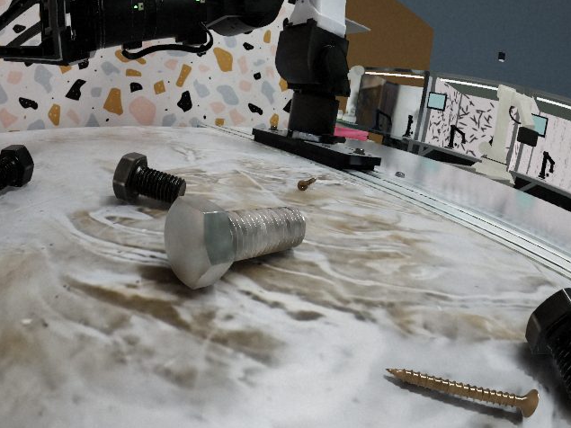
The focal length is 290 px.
Can you tell how far pixel (298,52) is from the camera? Report lengths in mm.
307 mm

Can you tell how far the silver screw seen at (214,238) is from the camera? Report lengths in mm.
73 mm

Can you tell how far pixel (133,102) is from the camera? Report lengths in mm.
503 mm

Can you tell how far pixel (330,273) is from the camera? Report lengths in mm.
101 mm

Can you tell how far pixel (105,165) is from the camera? Report lengths in mm.
190 mm

Can you tell how far pixel (324,363) is from the camera? Report lengths in mm.
61 mm

Distance of pixel (514,303) from camera < 50 mm?
no

